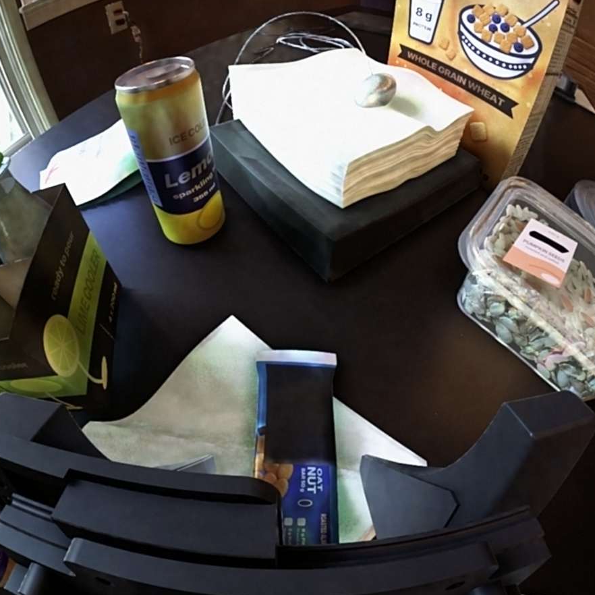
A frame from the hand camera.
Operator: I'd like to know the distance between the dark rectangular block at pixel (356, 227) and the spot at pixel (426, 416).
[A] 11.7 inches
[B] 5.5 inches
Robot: B
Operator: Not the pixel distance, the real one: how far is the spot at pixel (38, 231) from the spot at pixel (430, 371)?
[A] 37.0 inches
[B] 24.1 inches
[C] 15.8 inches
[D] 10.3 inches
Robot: D
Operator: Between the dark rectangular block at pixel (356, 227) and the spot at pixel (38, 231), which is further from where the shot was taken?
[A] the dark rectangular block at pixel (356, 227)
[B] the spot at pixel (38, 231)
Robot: A
